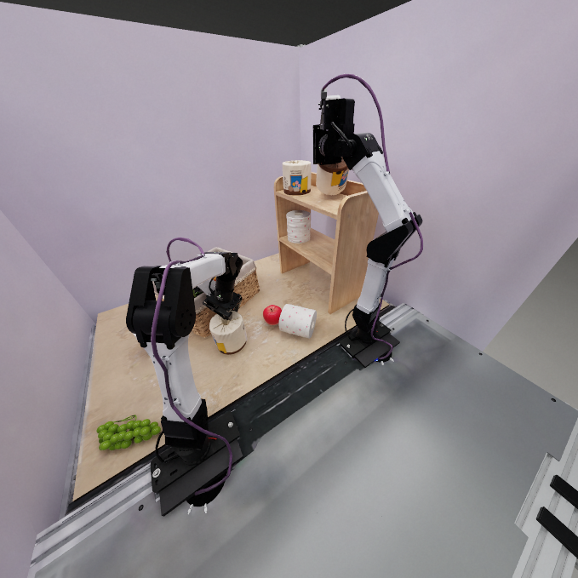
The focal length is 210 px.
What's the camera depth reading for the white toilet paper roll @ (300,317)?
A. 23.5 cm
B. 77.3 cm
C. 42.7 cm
B.
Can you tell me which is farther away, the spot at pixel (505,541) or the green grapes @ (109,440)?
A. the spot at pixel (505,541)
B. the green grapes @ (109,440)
B.
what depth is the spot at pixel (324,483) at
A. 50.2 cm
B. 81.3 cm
A.
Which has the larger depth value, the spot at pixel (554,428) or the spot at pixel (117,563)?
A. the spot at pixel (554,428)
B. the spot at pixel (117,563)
A.
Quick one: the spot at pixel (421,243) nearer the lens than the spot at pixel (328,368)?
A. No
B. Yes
B.
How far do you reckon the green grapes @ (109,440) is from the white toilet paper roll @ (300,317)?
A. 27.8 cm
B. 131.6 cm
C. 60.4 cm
C.
